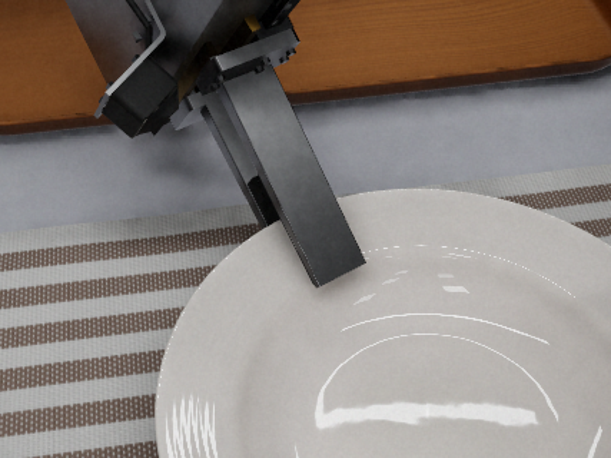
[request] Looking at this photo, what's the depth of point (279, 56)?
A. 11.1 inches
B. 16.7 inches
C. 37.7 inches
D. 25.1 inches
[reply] B
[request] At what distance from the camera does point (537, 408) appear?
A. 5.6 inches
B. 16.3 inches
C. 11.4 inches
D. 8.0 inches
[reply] B
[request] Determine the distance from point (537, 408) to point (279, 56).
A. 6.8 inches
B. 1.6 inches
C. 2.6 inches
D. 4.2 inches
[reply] A
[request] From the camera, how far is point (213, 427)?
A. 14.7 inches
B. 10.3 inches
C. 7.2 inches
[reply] A
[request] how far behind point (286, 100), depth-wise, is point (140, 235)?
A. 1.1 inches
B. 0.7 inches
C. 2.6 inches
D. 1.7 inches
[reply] C
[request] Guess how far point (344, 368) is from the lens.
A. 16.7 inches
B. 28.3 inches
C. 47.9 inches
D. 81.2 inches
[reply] A
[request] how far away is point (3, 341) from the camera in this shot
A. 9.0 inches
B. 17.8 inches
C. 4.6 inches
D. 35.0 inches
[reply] B
